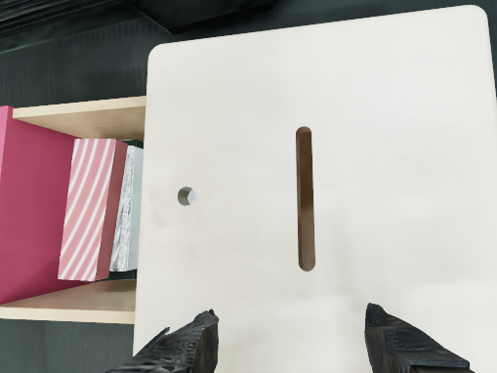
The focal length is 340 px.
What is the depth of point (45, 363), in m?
0.269
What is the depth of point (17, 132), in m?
0.192
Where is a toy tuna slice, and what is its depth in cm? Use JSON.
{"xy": [85, 224], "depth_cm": 17.9}
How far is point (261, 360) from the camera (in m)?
0.131
